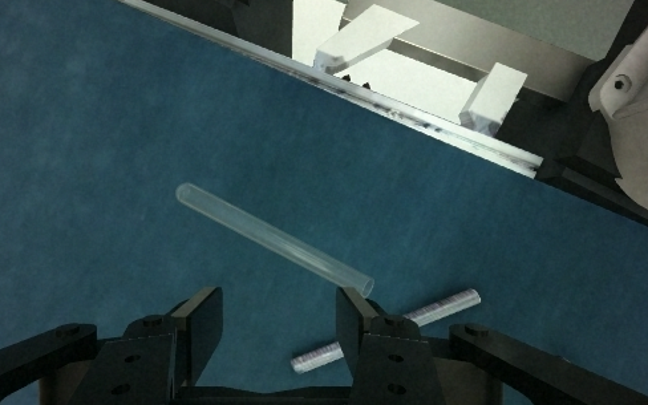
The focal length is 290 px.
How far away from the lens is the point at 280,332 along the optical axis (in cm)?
27.0

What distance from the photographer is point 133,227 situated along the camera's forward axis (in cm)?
25.5

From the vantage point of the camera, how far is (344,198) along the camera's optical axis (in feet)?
0.931

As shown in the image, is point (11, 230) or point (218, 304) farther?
point (11, 230)

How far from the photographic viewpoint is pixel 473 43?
1.154ft

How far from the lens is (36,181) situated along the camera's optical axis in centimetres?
24.5

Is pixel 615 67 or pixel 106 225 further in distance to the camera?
pixel 615 67

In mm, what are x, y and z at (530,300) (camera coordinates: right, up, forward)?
(196, -98, 304)

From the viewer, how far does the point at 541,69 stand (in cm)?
36.1

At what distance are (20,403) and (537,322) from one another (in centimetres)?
51.2

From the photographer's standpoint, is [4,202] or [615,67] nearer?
[4,202]

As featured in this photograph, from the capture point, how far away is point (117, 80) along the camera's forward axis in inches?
10.22

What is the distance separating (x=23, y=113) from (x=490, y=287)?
0.483 metres

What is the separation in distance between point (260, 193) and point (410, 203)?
14.6cm

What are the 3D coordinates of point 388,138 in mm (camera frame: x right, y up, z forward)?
(58, 59, 292)

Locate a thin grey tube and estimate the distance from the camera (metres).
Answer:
(465, 296), 0.282 metres

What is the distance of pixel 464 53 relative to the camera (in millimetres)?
350

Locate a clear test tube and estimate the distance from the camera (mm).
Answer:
[276, 244], 252 mm

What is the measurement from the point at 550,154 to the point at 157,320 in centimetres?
40.0
